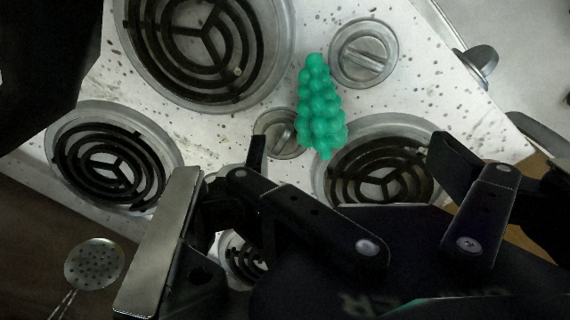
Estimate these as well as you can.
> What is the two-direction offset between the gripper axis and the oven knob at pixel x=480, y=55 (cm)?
14.5 cm right / 2.3 cm up.
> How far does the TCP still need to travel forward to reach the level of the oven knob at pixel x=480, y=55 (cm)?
12.9 cm.
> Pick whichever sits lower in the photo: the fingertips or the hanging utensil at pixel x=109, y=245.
The hanging utensil at pixel x=109, y=245.
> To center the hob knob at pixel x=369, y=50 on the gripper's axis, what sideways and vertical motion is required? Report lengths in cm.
2.9 cm right / 3.6 cm up.
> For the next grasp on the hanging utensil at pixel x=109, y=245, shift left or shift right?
Left.
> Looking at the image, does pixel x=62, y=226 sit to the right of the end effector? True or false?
False.
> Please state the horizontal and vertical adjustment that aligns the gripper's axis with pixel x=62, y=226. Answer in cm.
27.7 cm left / 15.2 cm down.
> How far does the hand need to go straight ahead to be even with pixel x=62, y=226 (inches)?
3.9 in.
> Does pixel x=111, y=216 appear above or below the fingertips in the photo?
Below.
